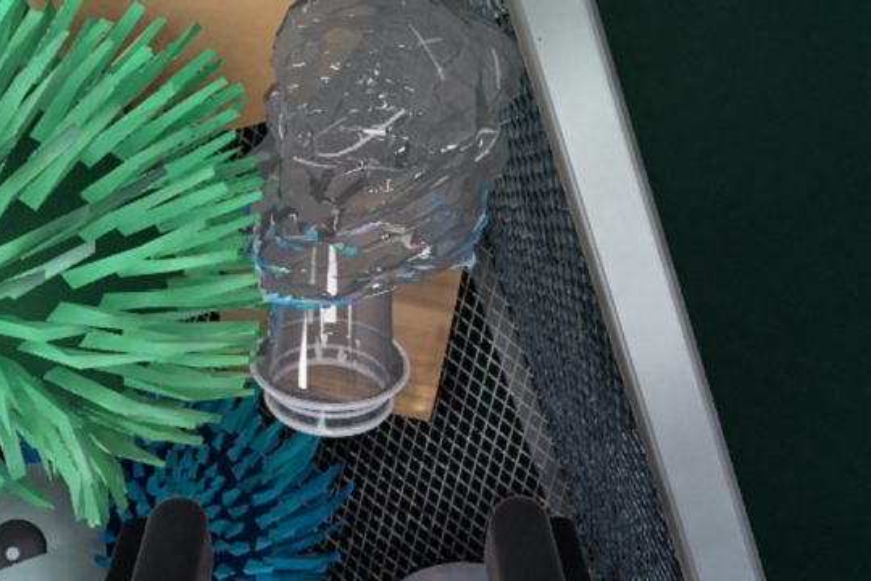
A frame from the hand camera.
[request] Teleop here — fingers closer to the surface at x=191, y=357 or the clear plastic bottle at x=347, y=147?
[reply] The surface at x=191, y=357 is nearest.
[request] How much farther forward along the gripper's pointing direction is the surface at x=775, y=29 than the fingertips?
[reply] Around 8.7 cm forward.
[request] aligned with the surface at x=44, y=501 within 3 cm? True or false?
[reply] false
[request] Estimate how much forward motion is left before the fingertips draw level with the surface at x=44, y=501.
[reply] Roughly 0.6 cm ahead of the tips.
[request] Should the TCP slide left or right to align with the surface at x=775, y=29?
[reply] Right, that's it.
